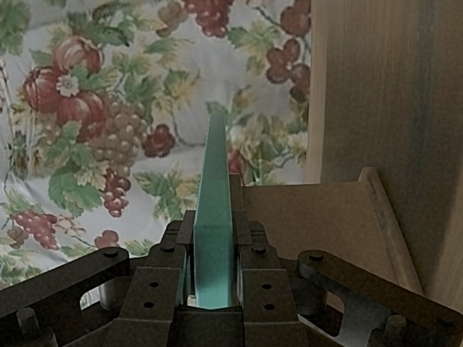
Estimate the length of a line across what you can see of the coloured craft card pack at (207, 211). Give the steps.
Physical span ≈ 1.3 cm
Edges: (195, 211), (231, 211)
Apparent span = 231 - 195 = 36 px
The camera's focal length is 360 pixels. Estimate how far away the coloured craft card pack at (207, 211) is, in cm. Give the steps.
Distance from the camera = focal length × physical span / apparent span = 360 × 1.3 / 36 = 13.0 cm
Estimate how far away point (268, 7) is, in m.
0.43
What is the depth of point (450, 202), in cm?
15.9
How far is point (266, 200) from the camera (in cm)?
24.2
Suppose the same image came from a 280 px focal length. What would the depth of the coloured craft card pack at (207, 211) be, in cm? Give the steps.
Distance from the camera = focal length × physical span / apparent span = 280 × 1.3 / 36 = 10.1 cm
